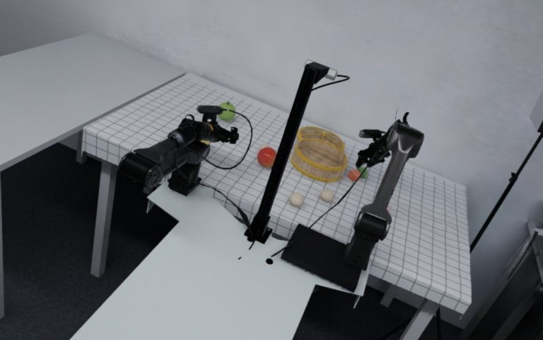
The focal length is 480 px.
**depth of the steamer basket at (314, 151)
A rough figure will do.**
6ft

**hey which is further back, the point at (282, 28) or the point at (273, 228)**
the point at (282, 28)

**Less than 18ft from the camera: is that where the point at (92, 213) is?**
yep

**Could you estimate how far the point at (247, 100) is from the camera? A rough figure will do.**
7ft

